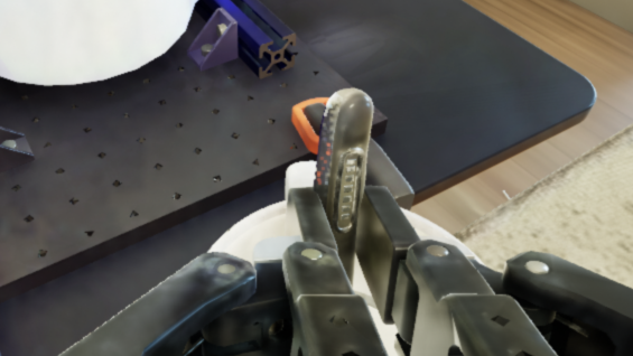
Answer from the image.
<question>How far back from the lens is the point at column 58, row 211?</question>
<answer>about 30.6 cm</answer>
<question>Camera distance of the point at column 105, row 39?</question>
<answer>about 31.3 cm</answer>
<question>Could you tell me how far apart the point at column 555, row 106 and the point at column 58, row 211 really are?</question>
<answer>about 31.8 cm</answer>
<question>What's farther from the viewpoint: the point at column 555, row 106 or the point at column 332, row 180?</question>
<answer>the point at column 555, row 106</answer>
